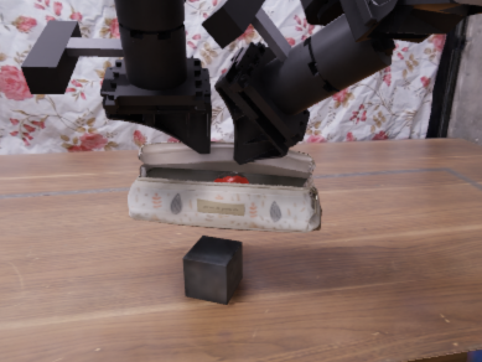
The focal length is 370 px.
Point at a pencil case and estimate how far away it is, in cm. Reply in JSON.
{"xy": [174, 167], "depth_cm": 46.3}
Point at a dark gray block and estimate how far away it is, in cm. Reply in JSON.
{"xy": [207, 260], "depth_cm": 40.8}
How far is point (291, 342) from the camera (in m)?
0.370
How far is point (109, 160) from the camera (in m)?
0.879
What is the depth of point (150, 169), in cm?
46.1
